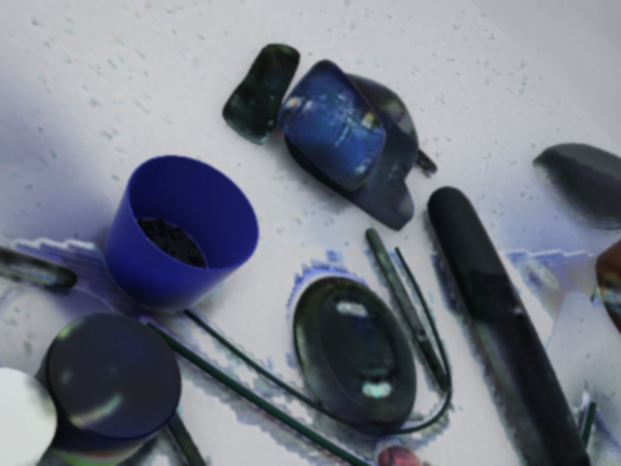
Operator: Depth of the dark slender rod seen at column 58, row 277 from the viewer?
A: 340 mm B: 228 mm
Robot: A
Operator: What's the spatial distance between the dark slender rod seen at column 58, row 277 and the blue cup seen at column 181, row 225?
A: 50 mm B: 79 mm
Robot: B
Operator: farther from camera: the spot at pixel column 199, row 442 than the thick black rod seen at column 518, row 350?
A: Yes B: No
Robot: B
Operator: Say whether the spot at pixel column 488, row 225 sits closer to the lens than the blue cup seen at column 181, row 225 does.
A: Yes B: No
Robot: B
